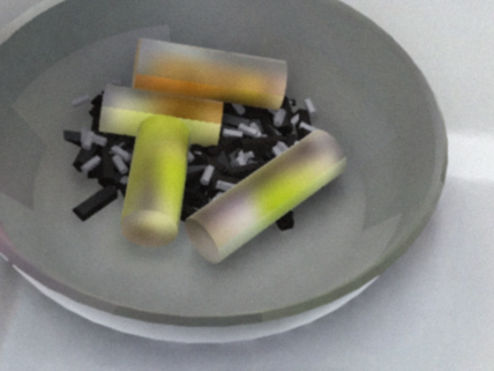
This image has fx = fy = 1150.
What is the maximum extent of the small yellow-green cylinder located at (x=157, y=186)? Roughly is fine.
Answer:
1 in
